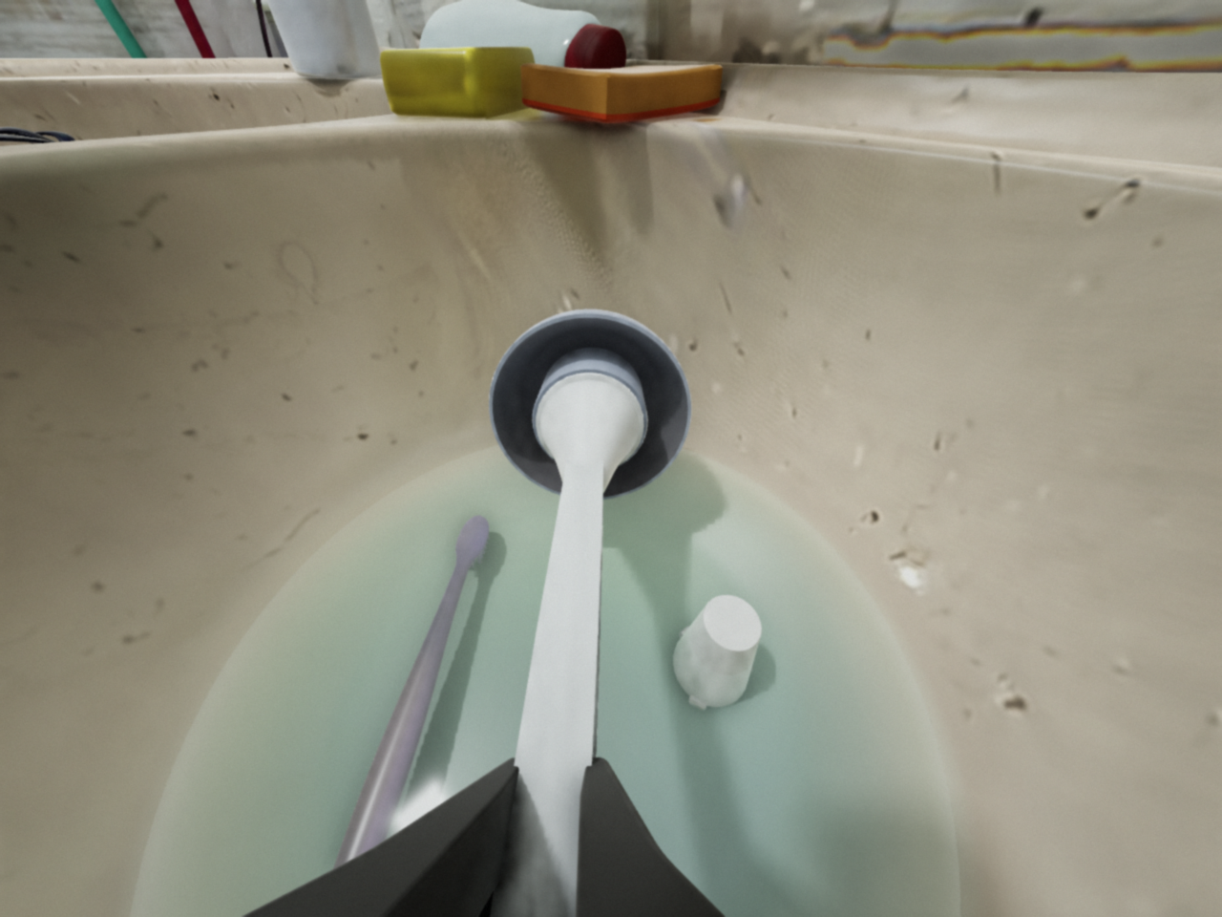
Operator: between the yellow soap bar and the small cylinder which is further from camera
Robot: the yellow soap bar
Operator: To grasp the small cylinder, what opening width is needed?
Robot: roughly 28 mm
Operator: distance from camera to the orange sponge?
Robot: roughly 221 mm
